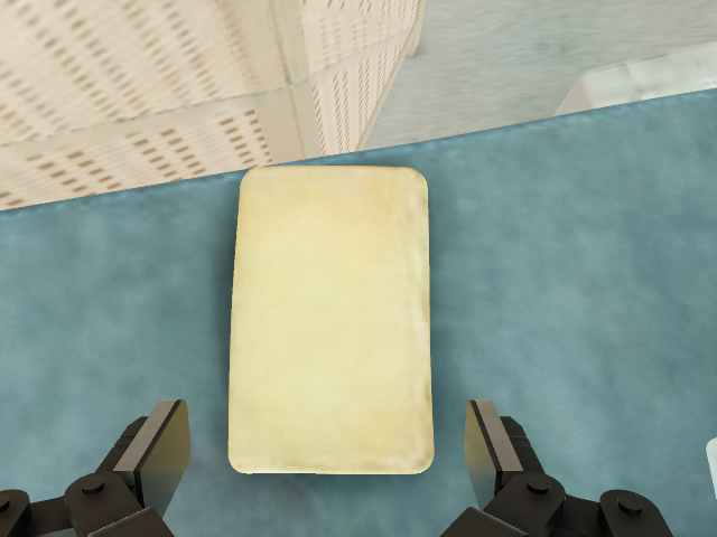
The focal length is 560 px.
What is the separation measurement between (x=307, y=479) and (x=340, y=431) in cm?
4.0

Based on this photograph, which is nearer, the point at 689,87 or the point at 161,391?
the point at 161,391

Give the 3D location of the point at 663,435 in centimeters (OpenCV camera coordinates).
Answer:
(11.8, 6.5, 21.7)

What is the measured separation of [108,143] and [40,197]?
0.290 ft

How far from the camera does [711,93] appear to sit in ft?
0.829

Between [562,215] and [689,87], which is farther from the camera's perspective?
[689,87]

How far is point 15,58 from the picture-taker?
0.341 m

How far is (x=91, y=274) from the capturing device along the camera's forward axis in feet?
0.763

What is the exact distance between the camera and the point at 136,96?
1.370 ft

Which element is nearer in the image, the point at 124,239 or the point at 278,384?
the point at 278,384

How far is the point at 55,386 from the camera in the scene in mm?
222

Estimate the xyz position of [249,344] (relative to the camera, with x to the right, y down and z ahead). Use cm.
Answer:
(-3.8, 2.6, 19.3)

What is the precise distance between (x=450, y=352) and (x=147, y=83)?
314 millimetres

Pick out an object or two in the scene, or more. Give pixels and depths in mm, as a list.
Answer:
- yellow sponge [340, 273]: 199 mm

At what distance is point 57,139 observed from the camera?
42.6cm

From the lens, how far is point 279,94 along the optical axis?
1.583 ft

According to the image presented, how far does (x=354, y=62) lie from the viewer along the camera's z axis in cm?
67.7

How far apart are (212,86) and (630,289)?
346 millimetres
